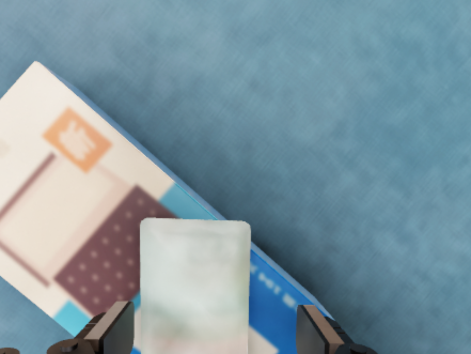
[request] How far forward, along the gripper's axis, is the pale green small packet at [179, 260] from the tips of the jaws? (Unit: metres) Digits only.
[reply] 0.019
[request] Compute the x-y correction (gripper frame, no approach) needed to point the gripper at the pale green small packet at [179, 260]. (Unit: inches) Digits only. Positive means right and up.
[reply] (-0.7, 0.9)
